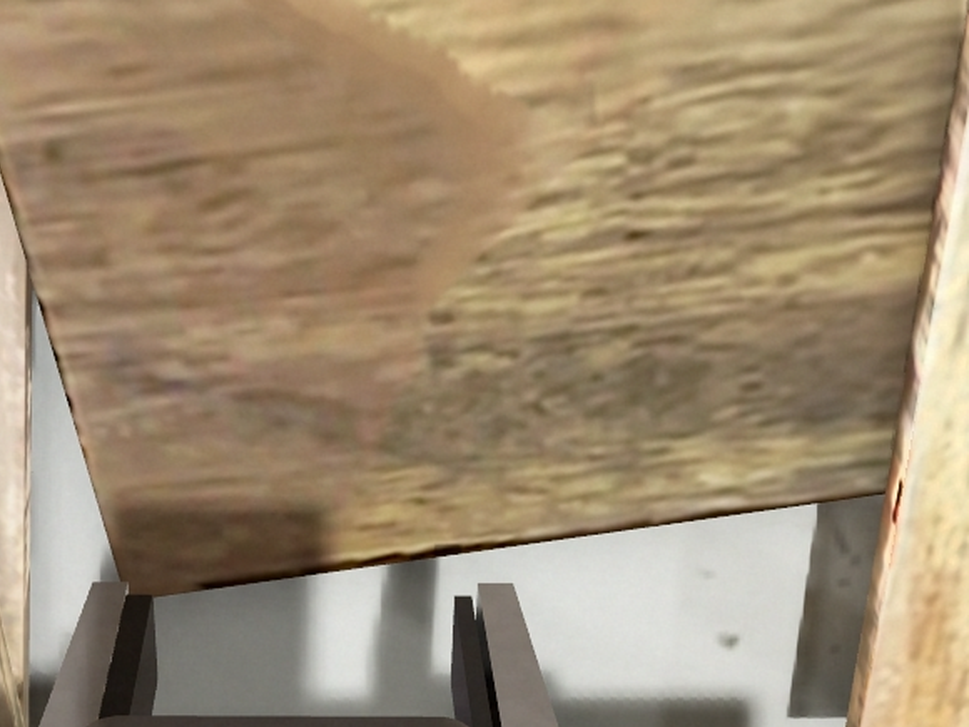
Relative to the jaws, the side-to-side position of the spot at pixel [832, 12] is 2.5 inches right.
Relative to the gripper's fingertips, the spot at pixel [555, 308] is positioned 1.3 inches right, 1.0 inches up and 1.5 inches forward.
Measured from the fingertips in the gripper frame, the spot at pixel [966, 101] lies 3.2 inches right, 2.1 inches up and 1.3 inches forward.
The remaining forward travel before the fingers are even with the spot at pixel [832, 12] is 1.5 inches.
On the wrist cam picture, the spot at pixel [832, 12] is away from where the fingers aim, vertically, by 2.5 inches up.
